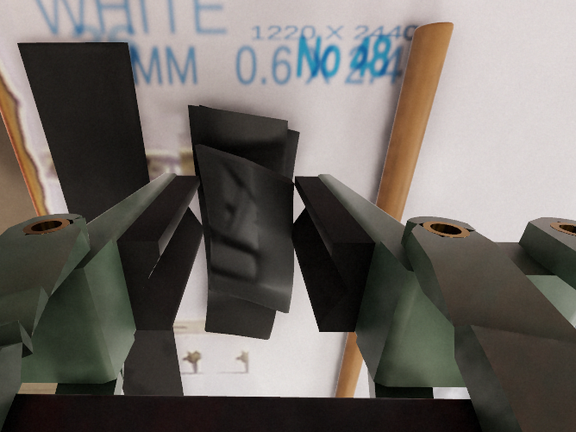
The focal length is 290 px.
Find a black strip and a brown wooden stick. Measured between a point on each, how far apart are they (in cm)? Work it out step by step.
Black strip: at (97, 172), depth ≈ 11.6 cm
Brown wooden stick: at (420, 95), depth ≈ 9.7 cm
Offset in the image plane ≈ 12.0 cm
Depth offset = 11.6 − 9.7 = 1.9 cm
Total distance = √(offset in the image plane² + depth offset²) = √(12.0² + 1.9²) = 12.1 cm
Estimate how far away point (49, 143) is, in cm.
11.1
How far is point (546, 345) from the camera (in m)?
0.023
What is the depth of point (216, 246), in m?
0.118
